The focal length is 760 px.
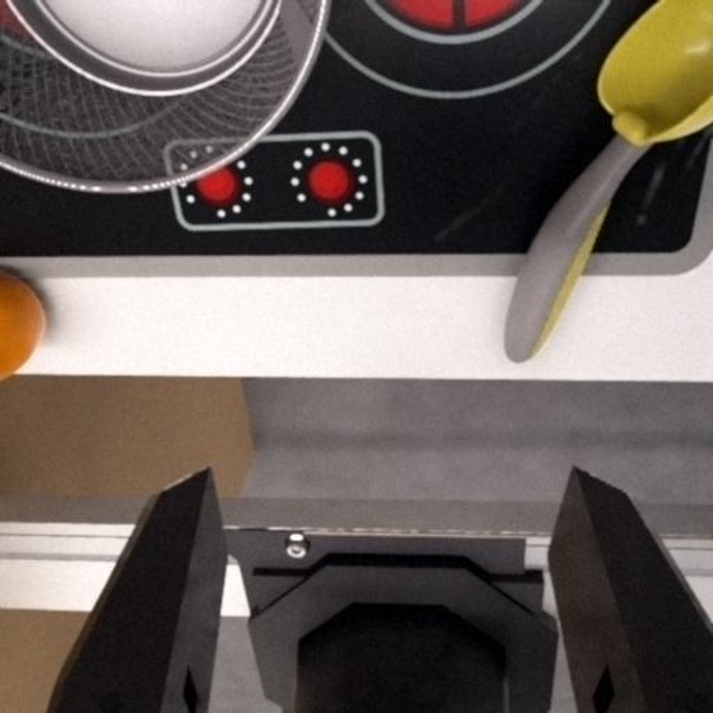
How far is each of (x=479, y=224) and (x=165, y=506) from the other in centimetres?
18.1

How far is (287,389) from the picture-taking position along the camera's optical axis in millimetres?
975

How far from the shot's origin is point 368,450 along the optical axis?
1.020 m

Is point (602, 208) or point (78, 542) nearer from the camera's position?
point (602, 208)

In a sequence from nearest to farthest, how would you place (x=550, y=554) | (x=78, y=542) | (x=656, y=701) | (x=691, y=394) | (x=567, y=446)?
(x=656, y=701)
(x=550, y=554)
(x=78, y=542)
(x=691, y=394)
(x=567, y=446)

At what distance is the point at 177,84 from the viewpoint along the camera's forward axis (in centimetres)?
24.3

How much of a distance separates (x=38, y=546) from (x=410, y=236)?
0.251m

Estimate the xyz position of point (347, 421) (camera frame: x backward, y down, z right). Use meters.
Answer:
(-0.995, 0.085, -0.012)

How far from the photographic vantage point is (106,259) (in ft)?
0.940

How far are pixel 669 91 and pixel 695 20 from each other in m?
0.020

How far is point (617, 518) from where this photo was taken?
0.110m

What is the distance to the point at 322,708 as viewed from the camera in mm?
333

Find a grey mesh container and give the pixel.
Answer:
[126, 28]

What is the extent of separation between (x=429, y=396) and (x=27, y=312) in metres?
0.711

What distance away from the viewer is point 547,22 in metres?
0.226

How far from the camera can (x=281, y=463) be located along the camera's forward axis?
1.048m

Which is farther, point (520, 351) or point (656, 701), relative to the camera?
point (520, 351)

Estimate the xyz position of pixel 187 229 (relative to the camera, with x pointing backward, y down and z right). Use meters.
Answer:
(-0.276, -0.046, -0.061)
